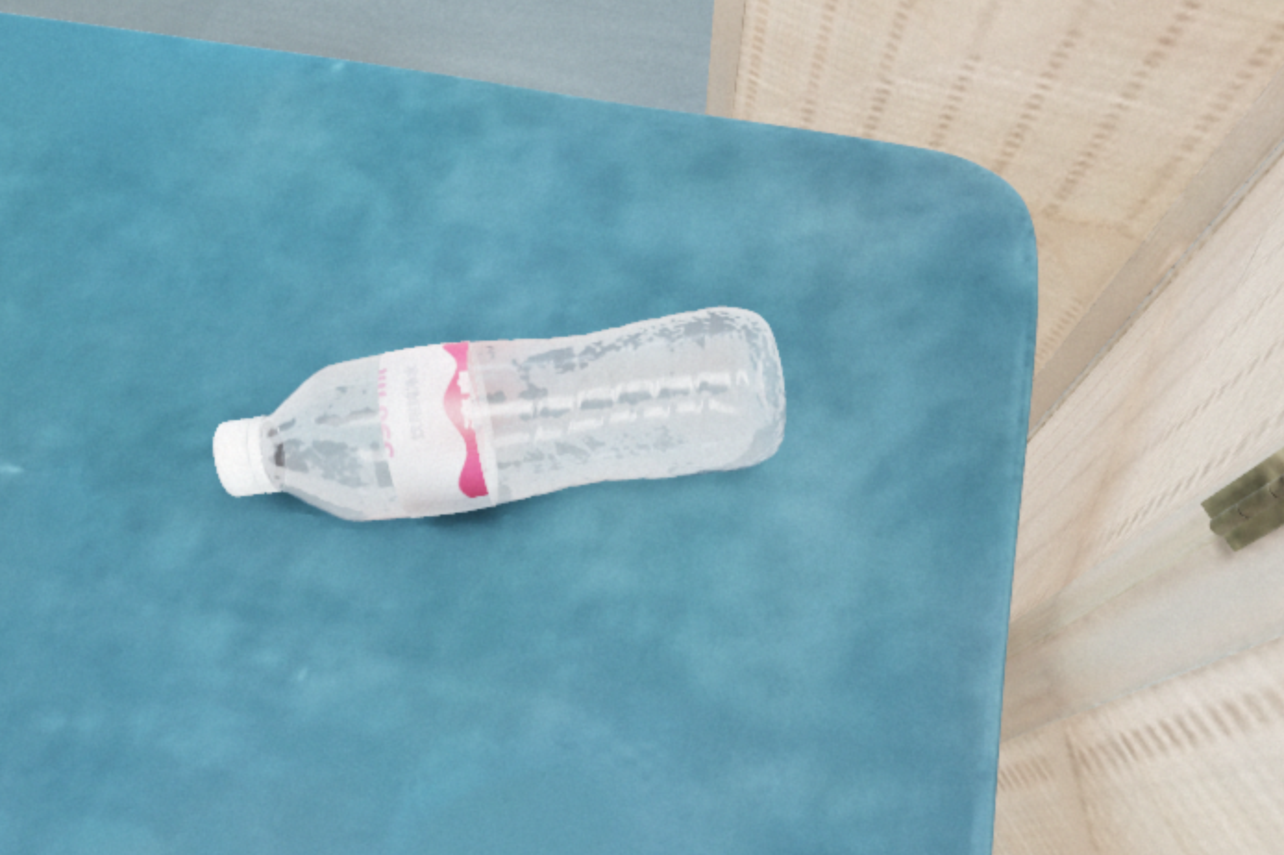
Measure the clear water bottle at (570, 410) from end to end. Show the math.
Real size ≈ 20.1 cm
Opposite edges: (261, 454), (782, 380)
Apparent size = √((782 - 261)² + (454 - 380)²) = 526 px
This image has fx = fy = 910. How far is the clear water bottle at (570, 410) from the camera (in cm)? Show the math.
Distance = focal length · real size / apparent size = 910 · 20.1 / 526 = 34.8 cm
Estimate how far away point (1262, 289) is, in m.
0.45
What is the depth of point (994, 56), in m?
0.76
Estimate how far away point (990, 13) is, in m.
0.73
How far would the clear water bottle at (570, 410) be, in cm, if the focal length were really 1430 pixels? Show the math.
Distance = focal length · real size / apparent size = 1430 · 20.1 / 526 = 54.6 cm
